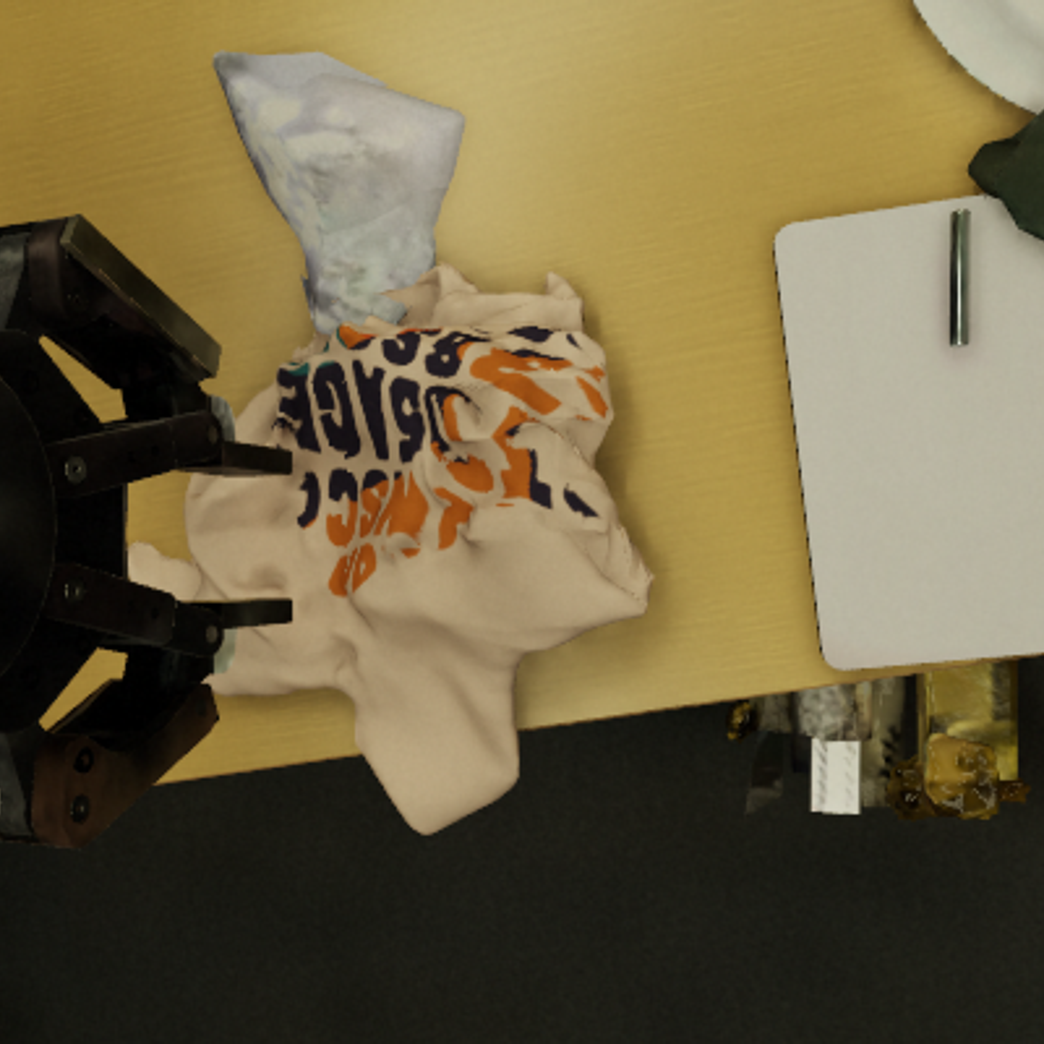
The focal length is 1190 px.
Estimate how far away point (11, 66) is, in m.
0.603
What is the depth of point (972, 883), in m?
1.206
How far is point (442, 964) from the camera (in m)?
1.301
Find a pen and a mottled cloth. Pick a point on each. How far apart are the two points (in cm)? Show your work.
Pen: at (959, 293), depth ≈ 50.6 cm
Mottled cloth: at (304, 110), depth ≈ 55.7 cm
Offset across the image ≈ 30.0 cm
Depth offset = 55.7 − 50.6 = 5.1 cm
Total distance = √(offset across the image² + depth offset²) = √(30.0² + 5.1²) = 30.4 cm
